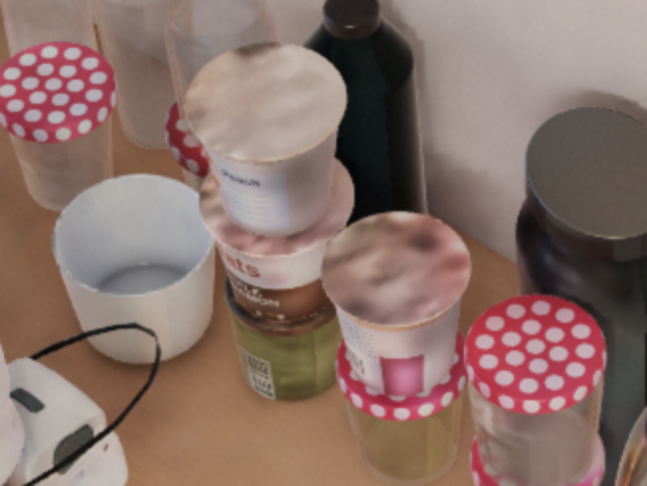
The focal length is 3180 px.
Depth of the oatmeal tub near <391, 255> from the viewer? Approx. 181 centimetres
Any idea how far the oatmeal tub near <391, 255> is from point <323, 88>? Approx. 10 centimetres
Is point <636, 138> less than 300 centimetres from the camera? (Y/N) Y
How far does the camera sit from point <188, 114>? Approx. 181 centimetres
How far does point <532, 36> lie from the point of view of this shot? Approx. 186 centimetres
